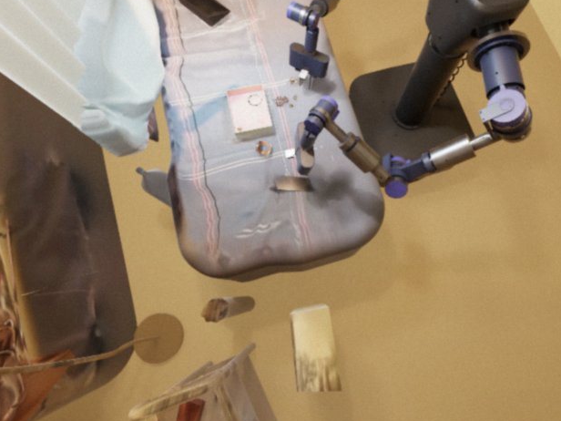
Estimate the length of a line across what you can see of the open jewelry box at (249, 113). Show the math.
Real span ~ 21.6 cm
Edge pixels: (244, 86), (254, 135)
Span in pixels = sqrt((254 - 244)**2 + (135 - 86)**2) = 50 px
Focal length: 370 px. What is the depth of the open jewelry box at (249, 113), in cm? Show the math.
Distance = focal length * real span / span in pixels = 370 * 21.6 / 50 = 159.8 cm
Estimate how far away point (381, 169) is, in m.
1.148
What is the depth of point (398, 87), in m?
1.975
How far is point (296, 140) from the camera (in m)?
1.242
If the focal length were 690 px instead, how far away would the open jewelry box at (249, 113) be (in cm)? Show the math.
Distance = focal length * real span / span in pixels = 690 * 21.6 / 50 = 298.1 cm
